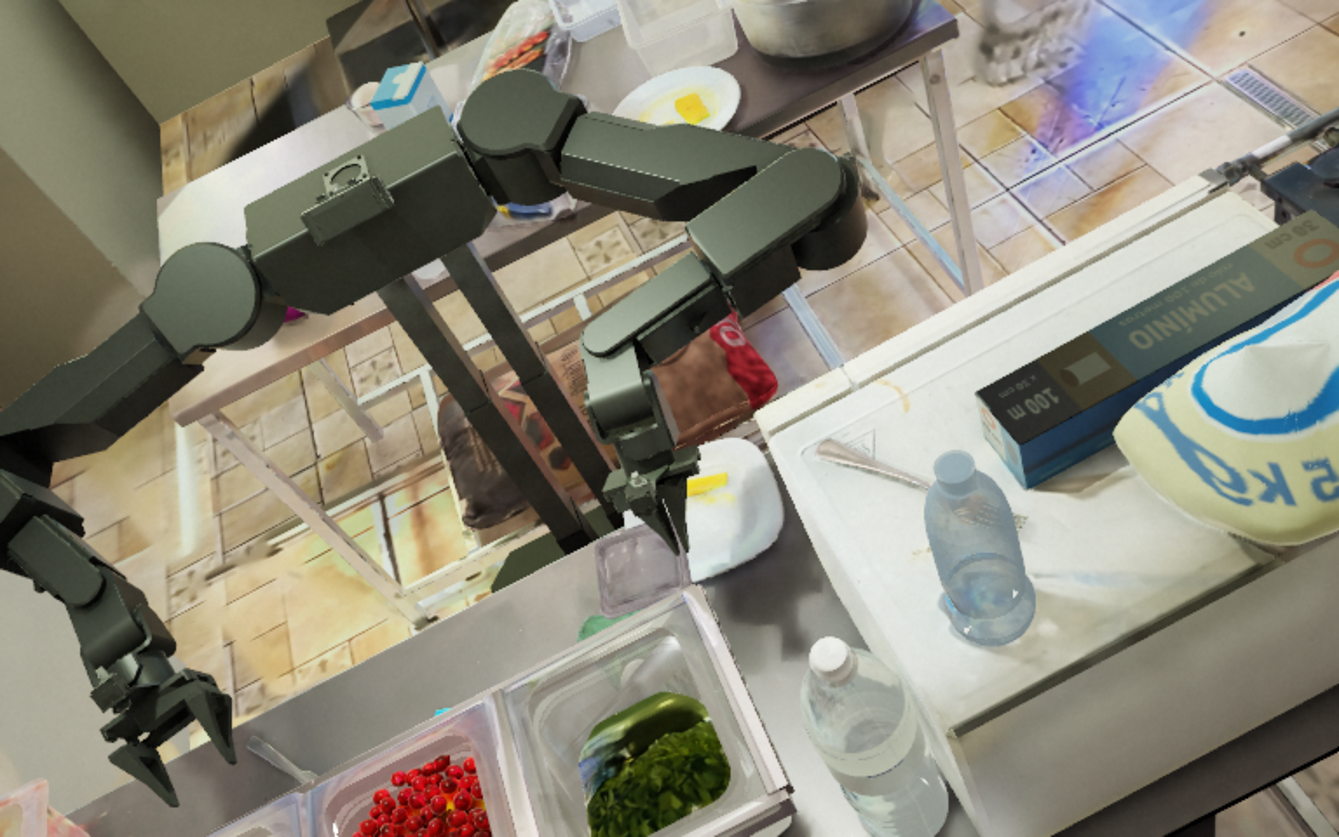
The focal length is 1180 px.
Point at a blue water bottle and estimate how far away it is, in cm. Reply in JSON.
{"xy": [985, 572], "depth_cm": 83.8}
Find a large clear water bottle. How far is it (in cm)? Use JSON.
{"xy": [900, 771], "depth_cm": 101.8}
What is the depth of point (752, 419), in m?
2.606
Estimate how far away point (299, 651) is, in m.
2.809
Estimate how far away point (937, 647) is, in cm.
94.3
